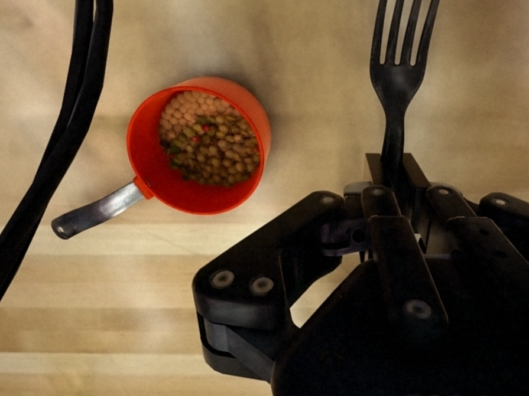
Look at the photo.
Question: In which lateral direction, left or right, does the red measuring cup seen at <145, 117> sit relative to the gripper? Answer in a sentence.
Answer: The lateral correction needed for the red measuring cup seen at <145, 117> is to the left.

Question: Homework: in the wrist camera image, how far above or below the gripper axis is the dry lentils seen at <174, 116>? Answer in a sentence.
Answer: The tool-frame vertical offset from the gripper line to the dry lentils seen at <174, 116> comes out to 1.7 centimetres up.

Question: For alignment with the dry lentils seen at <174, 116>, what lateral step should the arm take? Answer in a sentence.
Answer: To be in line with the dry lentils seen at <174, 116>, the fingertips should slide 11.7 centimetres to the left.

